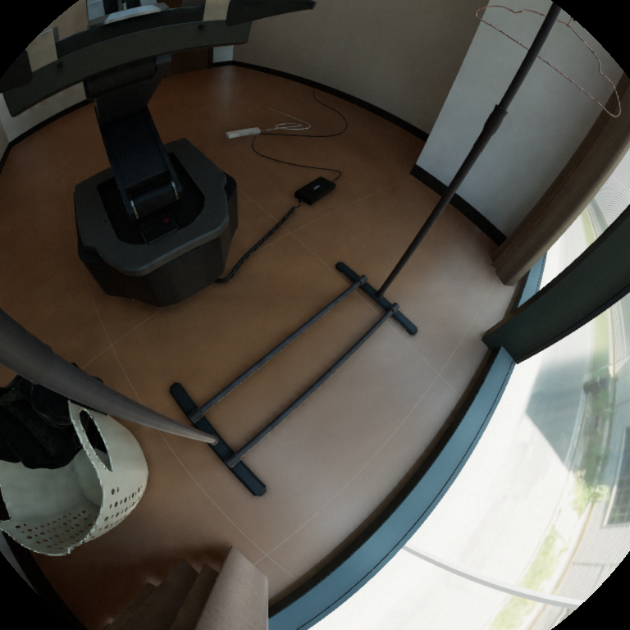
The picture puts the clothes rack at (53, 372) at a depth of 95 millimetres.
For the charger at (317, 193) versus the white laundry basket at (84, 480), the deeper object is the charger.
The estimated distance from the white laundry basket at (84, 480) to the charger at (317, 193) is 1396 millimetres.
